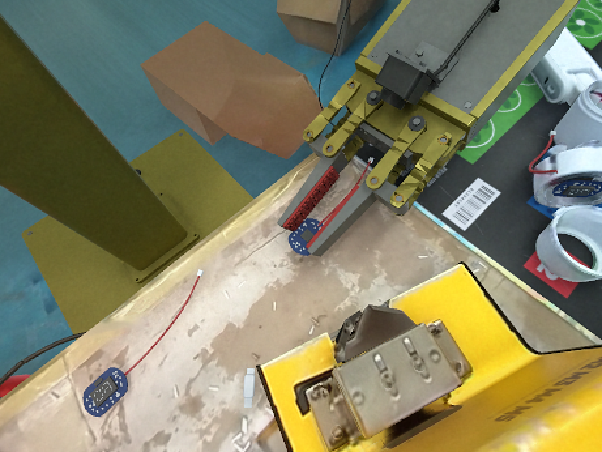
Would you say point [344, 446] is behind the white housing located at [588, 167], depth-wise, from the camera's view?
No.
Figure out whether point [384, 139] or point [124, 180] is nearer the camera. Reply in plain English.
The nearer one is point [384, 139].
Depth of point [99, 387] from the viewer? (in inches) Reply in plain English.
Depth: 8.6 in.
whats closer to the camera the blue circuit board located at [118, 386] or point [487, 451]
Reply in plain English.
The closer one is point [487, 451].
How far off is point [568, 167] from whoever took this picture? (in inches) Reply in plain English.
I'd say 9.1 in.
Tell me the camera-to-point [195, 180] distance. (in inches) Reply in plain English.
It's roughly 33.3 in from the lens.
